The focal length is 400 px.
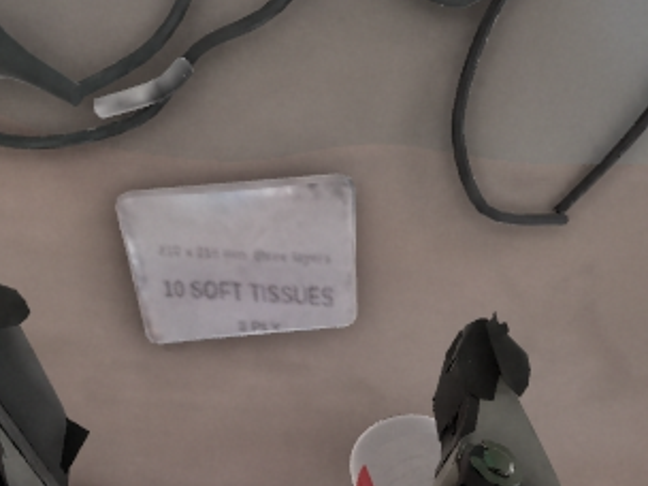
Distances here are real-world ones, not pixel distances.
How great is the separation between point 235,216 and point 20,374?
8.8 cm

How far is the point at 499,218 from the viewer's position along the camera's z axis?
0.176m

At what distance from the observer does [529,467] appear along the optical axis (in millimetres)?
87

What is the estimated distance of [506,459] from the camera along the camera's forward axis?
7.8 cm

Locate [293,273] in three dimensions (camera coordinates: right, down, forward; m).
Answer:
(-0.016, 0.012, 0.159)

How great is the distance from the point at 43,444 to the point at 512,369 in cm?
11.6

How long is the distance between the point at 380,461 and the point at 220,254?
119 mm

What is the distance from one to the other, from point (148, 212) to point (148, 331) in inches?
2.03

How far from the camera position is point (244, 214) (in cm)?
14.9

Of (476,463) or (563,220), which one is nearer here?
(476,463)

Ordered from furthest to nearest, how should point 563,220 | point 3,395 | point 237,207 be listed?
point 563,220
point 237,207
point 3,395

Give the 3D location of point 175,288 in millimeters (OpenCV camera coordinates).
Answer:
(-64, 18, 152)

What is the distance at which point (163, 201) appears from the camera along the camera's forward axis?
14.2 centimetres

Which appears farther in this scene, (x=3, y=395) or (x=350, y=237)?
(x=350, y=237)

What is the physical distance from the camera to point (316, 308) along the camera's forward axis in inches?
6.52

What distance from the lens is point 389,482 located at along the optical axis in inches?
6.70

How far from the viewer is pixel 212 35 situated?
0.452ft
